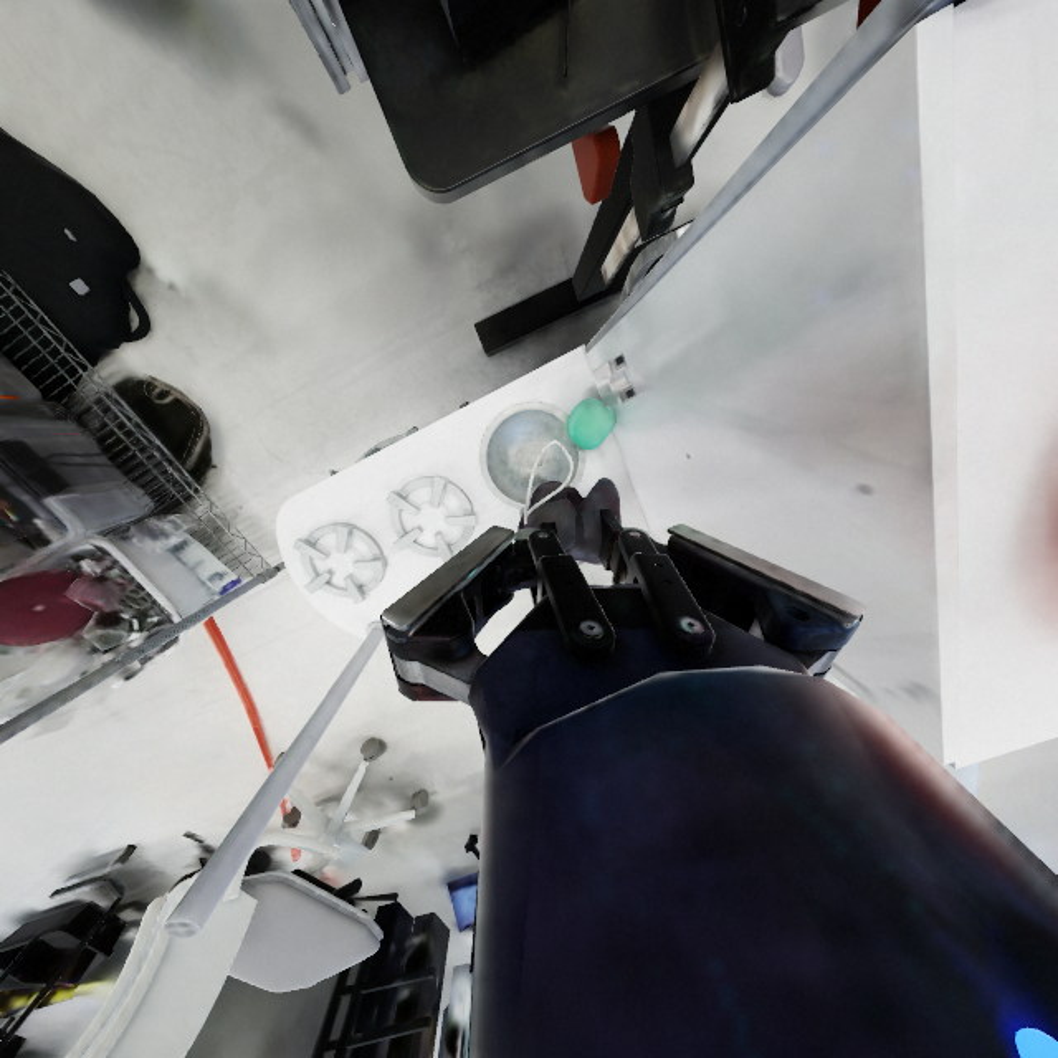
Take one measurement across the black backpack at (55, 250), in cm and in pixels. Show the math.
Physical size ≈ 24.9 cm
Edges: (21, 287), (101, 201)
Size in pixels = √((101 - 21)² + (287 - 201)²) = 117 px
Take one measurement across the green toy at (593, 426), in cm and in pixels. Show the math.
Physical size ≈ 5.8 cm
Edges: (572, 410), (606, 436)
Size in pixels = √((606 - 572)² + (436 - 410)²) = 43 px
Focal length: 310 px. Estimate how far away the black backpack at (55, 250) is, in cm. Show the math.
Depth = focal length · physical size / size in pixels = 310 · 24.9 / 117 = 66.0 cm
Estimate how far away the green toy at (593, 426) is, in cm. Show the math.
Depth = focal length · physical size / size in pixels = 310 · 5.8 / 43 = 41.8 cm
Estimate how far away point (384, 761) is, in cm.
128.4
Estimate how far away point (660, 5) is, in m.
0.147
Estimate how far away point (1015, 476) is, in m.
0.114
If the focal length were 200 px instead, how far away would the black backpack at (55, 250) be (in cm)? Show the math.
Depth = focal length · physical size / size in pixels = 200 · 24.9 / 117 = 42.6 cm
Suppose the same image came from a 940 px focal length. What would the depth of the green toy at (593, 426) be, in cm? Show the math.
Depth = focal length · physical size / size in pixels = 940 · 5.8 / 43 = 126.8 cm
